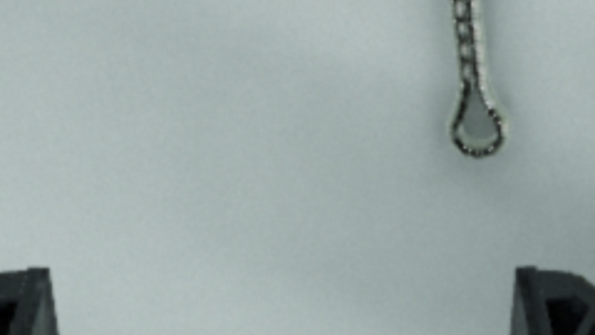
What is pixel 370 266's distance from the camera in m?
0.194

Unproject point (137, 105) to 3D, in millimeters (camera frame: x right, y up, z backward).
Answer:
(-24, 9, -190)

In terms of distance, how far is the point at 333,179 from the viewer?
18.8 cm

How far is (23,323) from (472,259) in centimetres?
10.0

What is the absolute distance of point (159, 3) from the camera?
0.597 feet

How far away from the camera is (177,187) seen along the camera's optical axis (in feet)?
0.639

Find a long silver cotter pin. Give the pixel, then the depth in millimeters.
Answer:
(474, 58), 170 millimeters

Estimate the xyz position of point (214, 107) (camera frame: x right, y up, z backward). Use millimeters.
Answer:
(-12, 9, -187)

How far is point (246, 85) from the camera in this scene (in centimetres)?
18.5

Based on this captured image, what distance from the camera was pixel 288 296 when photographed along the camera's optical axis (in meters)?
0.199

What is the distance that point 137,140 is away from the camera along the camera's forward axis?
19.3 cm

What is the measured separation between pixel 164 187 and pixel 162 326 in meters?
0.026

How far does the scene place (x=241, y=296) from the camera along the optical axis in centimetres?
20.1

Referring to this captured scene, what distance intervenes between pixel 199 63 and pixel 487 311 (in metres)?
0.057
